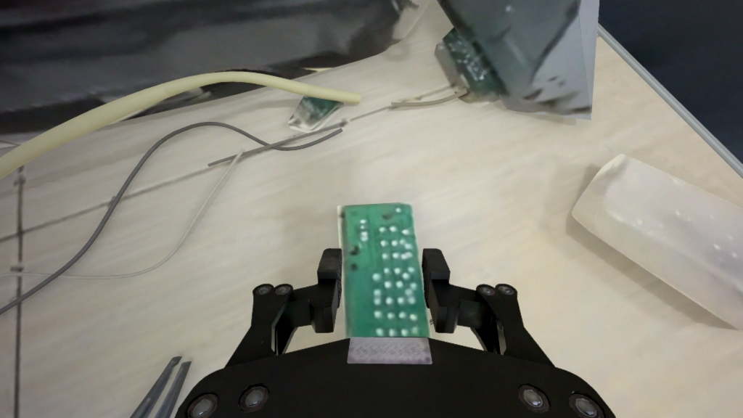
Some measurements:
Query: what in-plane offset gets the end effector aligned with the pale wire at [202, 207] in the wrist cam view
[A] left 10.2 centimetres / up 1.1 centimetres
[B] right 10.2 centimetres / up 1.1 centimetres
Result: [A]
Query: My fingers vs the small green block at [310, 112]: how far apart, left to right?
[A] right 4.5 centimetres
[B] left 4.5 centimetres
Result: [B]
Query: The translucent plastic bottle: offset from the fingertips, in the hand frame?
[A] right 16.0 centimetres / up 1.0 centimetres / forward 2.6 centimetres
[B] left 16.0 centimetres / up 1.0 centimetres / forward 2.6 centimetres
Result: [A]
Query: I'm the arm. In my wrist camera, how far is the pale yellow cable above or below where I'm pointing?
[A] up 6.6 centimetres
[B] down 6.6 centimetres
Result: [A]
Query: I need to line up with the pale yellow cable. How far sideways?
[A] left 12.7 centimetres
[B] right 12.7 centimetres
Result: [A]
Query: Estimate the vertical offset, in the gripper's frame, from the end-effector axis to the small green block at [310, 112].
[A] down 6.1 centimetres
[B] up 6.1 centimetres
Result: [B]
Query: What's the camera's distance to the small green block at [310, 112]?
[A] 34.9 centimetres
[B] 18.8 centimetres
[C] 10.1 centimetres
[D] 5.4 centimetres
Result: [B]
